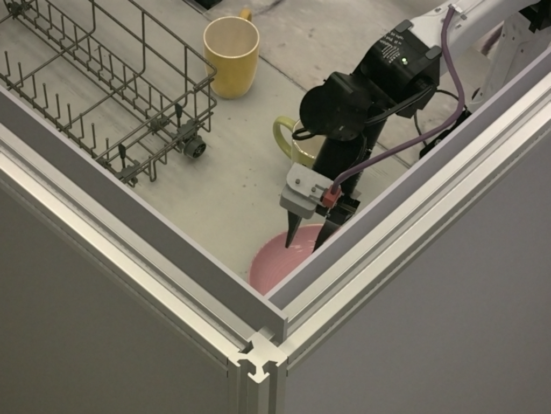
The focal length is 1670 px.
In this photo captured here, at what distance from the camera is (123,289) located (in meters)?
1.200

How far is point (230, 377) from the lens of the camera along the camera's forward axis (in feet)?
3.797

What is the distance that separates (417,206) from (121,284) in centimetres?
22.3

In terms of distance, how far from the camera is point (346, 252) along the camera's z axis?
1.231 meters

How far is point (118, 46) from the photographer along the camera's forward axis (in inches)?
97.73

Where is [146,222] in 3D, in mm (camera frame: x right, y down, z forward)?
(-93, 11, 1196)

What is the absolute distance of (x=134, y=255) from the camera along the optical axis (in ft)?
3.933

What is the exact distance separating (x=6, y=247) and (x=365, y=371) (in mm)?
327

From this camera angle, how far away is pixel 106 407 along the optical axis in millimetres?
1507

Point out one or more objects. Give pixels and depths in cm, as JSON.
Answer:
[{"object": "grey wire dish rack", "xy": [198, 148], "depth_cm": 233.3}, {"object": "yellow mug", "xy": [239, 42], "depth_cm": 242.2}]

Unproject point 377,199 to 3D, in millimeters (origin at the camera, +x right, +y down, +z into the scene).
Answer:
(75, -5, 1223)

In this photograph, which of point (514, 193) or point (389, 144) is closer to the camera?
point (514, 193)

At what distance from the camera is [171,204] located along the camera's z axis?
7.580 ft

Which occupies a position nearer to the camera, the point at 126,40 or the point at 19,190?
the point at 19,190

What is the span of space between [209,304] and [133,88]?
4.267 feet

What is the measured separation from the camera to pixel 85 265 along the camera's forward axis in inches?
52.47

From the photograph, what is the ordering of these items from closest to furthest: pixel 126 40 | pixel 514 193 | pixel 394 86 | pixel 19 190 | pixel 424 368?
pixel 19 190
pixel 514 193
pixel 424 368
pixel 394 86
pixel 126 40

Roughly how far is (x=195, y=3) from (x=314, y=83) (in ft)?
0.785
